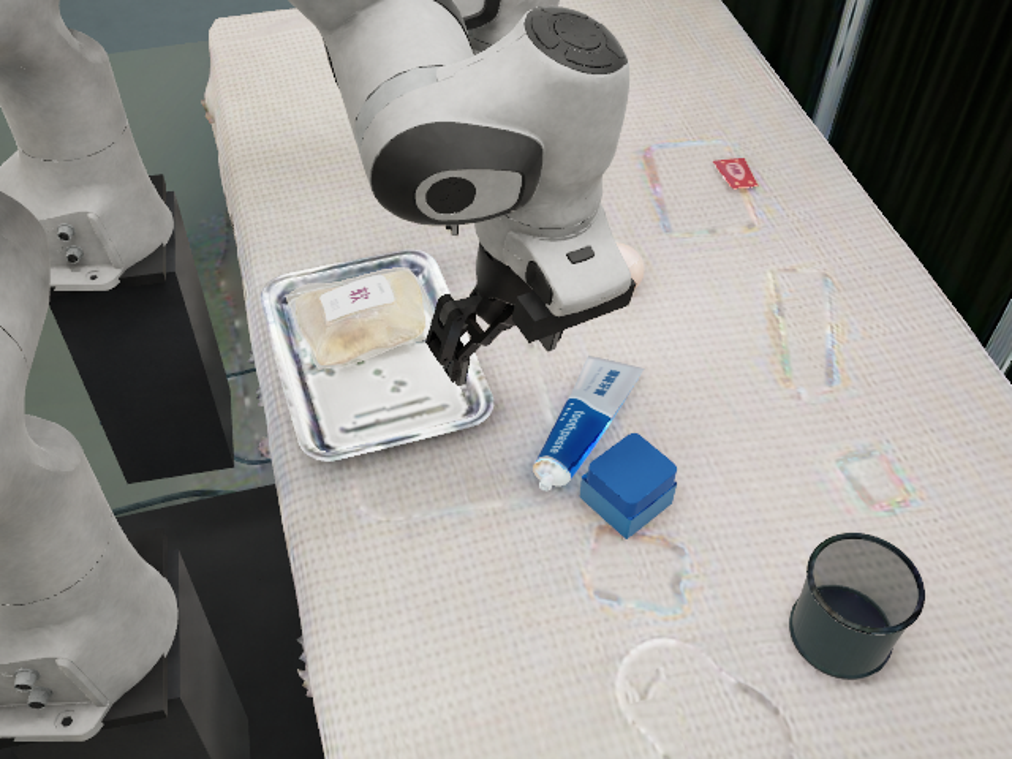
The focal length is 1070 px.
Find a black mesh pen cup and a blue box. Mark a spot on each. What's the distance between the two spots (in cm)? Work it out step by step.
Black mesh pen cup: pixel (859, 601), depth: about 91.0 cm
Blue box: pixel (645, 483), depth: about 92.8 cm
Gap across the image: about 20.4 cm
Depth gap = 92.8 - 91.0 = 1.8 cm
Straight-line distance = sqrt(gap across the image^2 + depth gap^2) = sqrt(20.4^2 + 1.8^2) = 20.5 cm
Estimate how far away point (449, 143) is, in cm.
65.9
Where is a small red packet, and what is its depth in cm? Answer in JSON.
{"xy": [736, 166], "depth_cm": 128.5}
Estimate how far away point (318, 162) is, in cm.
129.8
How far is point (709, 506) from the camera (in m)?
0.976
